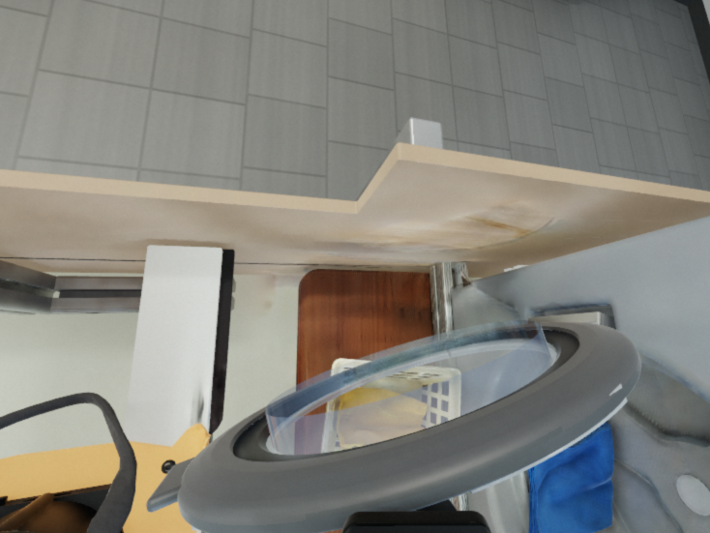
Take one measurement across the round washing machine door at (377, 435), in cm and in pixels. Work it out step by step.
Physical size ≈ 20.7 cm
Endpoints: (146, 504), (640, 358)
Apparent size = √((640 − 146)² + (504 − 358)²) = 515 px
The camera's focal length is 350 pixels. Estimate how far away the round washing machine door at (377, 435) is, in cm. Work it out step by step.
Depth = focal length × physical size / apparent size = 350 × 20.7 / 515 = 14.1 cm
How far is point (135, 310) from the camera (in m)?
0.40
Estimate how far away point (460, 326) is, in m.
0.42
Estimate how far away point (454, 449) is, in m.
0.10
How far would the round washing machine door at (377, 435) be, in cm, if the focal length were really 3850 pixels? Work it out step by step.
Depth = focal length × physical size / apparent size = 3850 × 20.7 / 515 = 154.7 cm
